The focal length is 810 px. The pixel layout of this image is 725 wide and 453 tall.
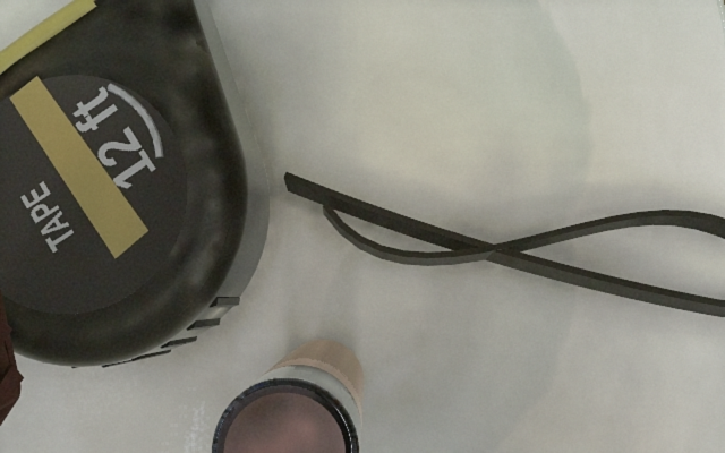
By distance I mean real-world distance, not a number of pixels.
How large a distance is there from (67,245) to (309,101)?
2.53 inches

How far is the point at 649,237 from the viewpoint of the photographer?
6.91 inches

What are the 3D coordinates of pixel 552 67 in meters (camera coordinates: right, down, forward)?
(0.042, -0.035, 0.180)

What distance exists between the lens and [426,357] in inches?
7.04

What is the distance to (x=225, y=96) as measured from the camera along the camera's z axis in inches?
6.00

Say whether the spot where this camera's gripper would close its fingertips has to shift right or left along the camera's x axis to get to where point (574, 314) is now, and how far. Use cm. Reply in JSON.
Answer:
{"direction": "right", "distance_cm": 4.3}

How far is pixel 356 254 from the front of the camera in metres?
0.181

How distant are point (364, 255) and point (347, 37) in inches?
1.94

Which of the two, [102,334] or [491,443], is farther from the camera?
[491,443]

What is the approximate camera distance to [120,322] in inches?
5.61

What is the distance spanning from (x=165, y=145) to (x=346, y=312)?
0.190ft

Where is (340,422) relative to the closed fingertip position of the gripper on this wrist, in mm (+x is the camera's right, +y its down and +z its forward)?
(-6, 17, 26)

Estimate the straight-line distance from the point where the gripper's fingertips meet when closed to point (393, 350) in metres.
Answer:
0.106

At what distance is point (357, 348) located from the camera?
0.179 m

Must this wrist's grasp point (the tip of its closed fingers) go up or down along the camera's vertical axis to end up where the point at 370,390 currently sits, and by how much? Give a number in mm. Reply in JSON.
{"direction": "down", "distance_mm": 29}

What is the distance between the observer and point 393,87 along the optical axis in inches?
7.20

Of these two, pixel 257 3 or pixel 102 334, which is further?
pixel 257 3

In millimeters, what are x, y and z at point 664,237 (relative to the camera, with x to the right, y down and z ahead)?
(65, 2, 175)

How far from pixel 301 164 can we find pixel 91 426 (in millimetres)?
74

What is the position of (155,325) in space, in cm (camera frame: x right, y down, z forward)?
(-3.6, 1.7, 14.4)

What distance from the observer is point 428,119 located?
182mm

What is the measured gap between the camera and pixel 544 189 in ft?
0.590

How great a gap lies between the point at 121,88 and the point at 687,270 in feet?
0.395

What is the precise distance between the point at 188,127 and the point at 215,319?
4.2cm
